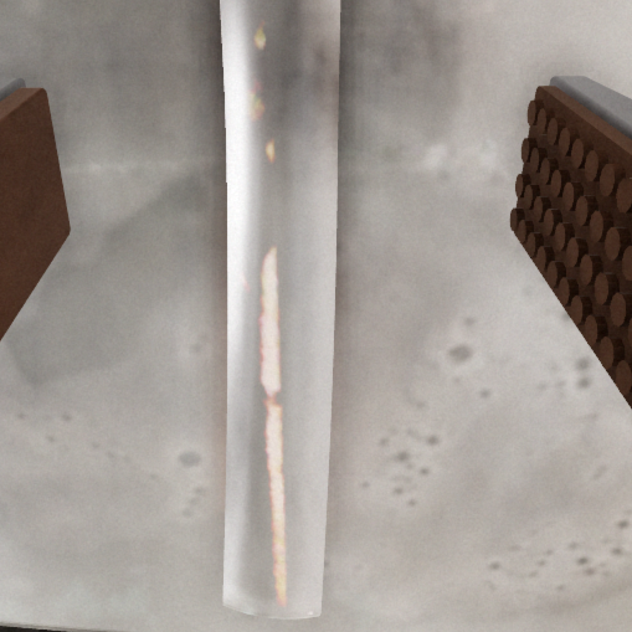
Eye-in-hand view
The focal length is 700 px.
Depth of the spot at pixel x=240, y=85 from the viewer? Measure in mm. 95 mm from the camera.
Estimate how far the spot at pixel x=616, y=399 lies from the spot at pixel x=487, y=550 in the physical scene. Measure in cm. I'd say 4.9 cm.
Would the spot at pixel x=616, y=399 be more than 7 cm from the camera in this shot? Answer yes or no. yes
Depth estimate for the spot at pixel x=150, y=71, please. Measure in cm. The depth is 10.7 cm.
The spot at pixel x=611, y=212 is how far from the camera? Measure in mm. It's 69 mm away.
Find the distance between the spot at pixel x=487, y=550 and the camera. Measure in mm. The depth is 168 mm.
